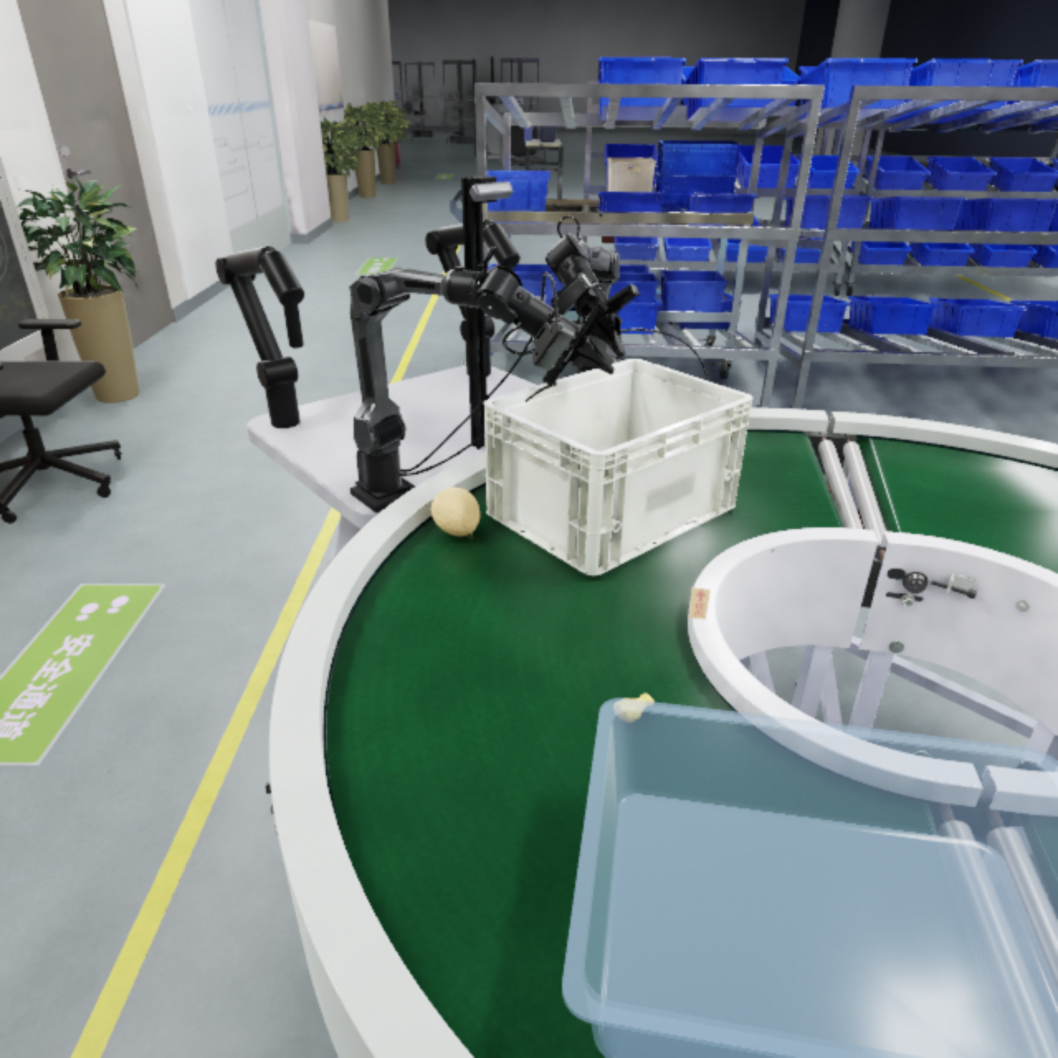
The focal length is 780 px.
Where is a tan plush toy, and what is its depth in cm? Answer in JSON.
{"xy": [460, 505], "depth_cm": 138.2}
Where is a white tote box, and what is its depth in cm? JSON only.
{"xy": [552, 473], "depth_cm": 130.5}
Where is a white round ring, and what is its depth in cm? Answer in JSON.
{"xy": [967, 629], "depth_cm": 136.2}
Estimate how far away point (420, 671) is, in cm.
109.6
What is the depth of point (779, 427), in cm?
184.4
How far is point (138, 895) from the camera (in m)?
1.685
